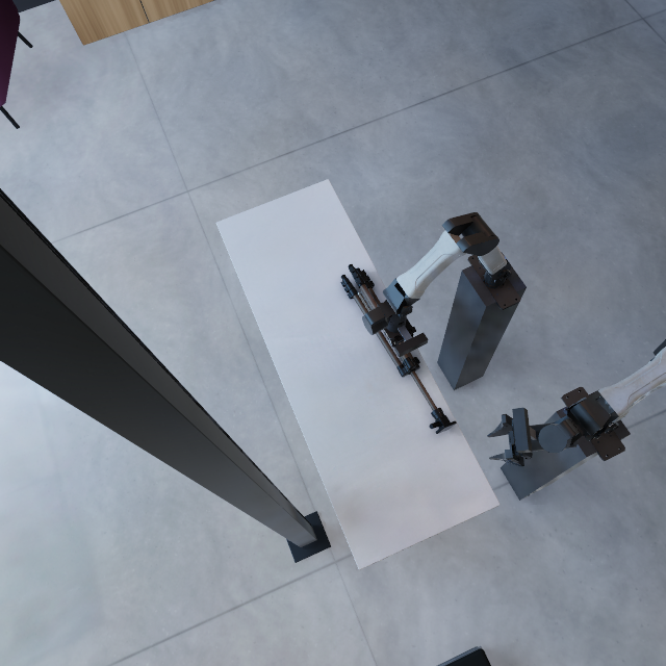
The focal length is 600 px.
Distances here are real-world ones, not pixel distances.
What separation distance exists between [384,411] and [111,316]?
1261mm

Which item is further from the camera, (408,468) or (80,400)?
(408,468)

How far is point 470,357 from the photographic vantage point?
2186 mm

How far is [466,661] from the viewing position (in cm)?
201.8

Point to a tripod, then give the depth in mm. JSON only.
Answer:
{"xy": [409, 369], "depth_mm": 1728}

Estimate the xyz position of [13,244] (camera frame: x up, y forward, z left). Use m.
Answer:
(0.056, 0.379, 0.203)

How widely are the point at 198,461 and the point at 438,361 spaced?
178.8cm

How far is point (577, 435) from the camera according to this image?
1235 millimetres

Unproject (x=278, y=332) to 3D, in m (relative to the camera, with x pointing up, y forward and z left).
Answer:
(0.002, 1.862, 0.170)

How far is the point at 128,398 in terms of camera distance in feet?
1.971

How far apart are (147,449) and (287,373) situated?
1068 millimetres

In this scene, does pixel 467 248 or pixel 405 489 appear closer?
pixel 467 248

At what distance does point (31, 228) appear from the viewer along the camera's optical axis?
1.418 feet

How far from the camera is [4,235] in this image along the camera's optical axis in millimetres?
371

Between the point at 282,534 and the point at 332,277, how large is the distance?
2.663 feet

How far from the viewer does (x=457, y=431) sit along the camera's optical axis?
67.03 inches

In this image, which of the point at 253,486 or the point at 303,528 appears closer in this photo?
the point at 253,486

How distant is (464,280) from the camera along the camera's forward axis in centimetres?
184.8
